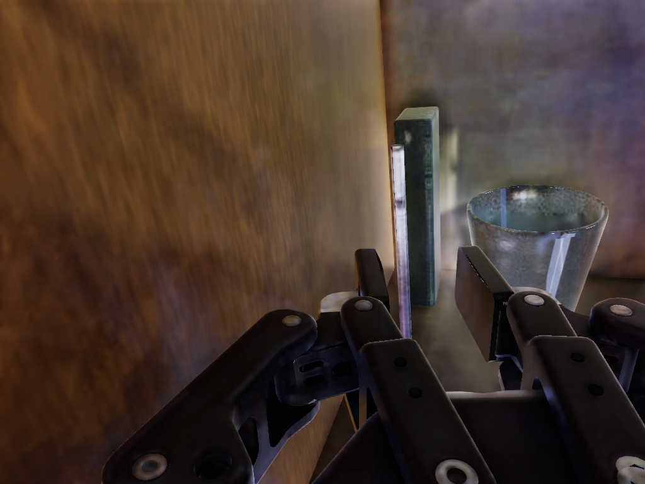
the spot at pixel (426, 55) horizontal side vs hand = right
the spot at pixel (294, 39) horizontal side vs hand = left
the spot at pixel (443, 63) horizontal side vs hand = right
TCP approach offset of the thin pale upright slab at pixel (405, 322) = 4 centimeters
wrist frame vert delta from the gripper's centerline to the thin pale upright slab at pixel (405, 322) = 5 centimeters down
hand-cam up/down offset from the gripper axis to the spot at pixel (294, 39) = 7 centimeters up
